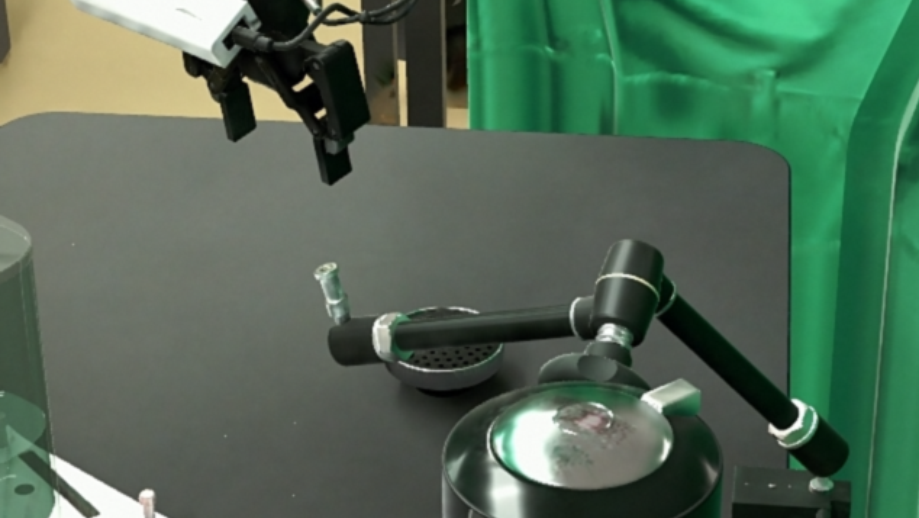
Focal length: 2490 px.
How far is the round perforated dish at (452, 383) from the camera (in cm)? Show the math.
True size ≈ 7.1 cm
Edge pixels: (402, 382), (499, 366)
Size in the image = √((499 − 402)² + (382 − 366)²) = 98 px
Distance = focal length × true size / size in the image = 2490 × 7.1 / 98 = 180.4 cm
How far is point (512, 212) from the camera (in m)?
2.050
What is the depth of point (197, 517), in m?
1.687
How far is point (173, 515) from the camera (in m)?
1.689
